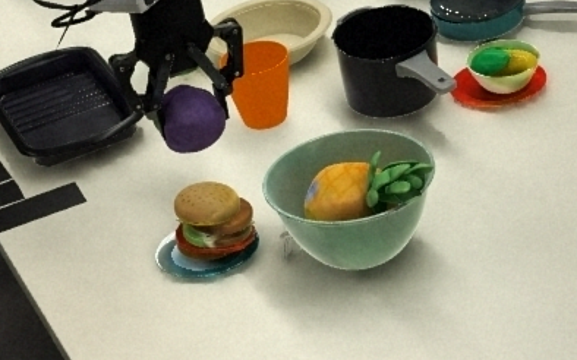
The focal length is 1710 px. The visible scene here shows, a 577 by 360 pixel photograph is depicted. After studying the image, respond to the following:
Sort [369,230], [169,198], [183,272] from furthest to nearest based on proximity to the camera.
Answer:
[169,198] → [183,272] → [369,230]

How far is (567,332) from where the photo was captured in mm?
1545

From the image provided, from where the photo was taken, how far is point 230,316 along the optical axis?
5.397 feet

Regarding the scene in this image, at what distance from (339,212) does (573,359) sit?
26.9 cm

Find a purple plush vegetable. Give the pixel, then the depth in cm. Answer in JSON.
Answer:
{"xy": [196, 125], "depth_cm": 176.6}

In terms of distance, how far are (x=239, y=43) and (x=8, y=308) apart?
1.465 metres

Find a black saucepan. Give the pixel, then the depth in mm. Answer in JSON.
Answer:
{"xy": [377, 81], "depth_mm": 1876}

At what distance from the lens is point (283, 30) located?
212.5cm

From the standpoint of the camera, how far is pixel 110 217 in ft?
6.009

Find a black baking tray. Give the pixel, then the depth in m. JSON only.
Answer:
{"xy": [46, 111], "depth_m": 2.051}

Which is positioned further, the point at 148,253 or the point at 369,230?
the point at 148,253

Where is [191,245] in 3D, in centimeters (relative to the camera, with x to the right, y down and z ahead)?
(-9.7, 6.5, 170.8)

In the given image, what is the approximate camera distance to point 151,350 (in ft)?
5.312

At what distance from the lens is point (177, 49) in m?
1.754

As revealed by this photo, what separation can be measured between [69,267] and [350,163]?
12.62 inches

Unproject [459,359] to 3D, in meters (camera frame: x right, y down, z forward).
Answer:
(0.152, 0.160, 1.537)

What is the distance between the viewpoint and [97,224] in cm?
182.3

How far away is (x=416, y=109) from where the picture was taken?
6.250 ft

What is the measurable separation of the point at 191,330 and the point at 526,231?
1.123 feet

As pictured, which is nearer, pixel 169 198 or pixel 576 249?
pixel 576 249
